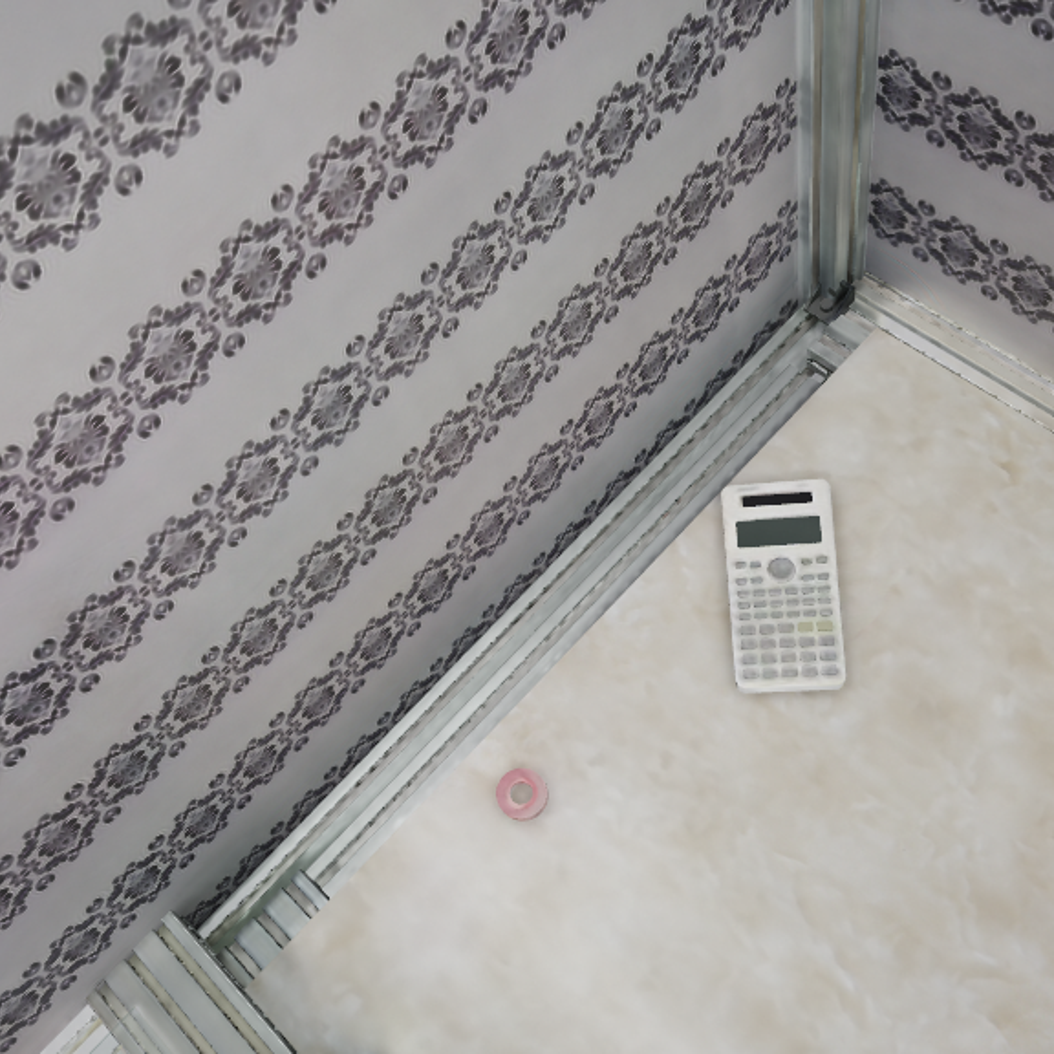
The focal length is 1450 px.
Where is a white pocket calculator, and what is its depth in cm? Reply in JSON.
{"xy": [767, 584], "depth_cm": 105.2}
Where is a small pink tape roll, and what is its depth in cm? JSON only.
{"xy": [538, 806], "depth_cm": 103.3}
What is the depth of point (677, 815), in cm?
101.2
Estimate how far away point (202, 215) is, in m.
0.66
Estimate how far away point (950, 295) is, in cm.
110.8
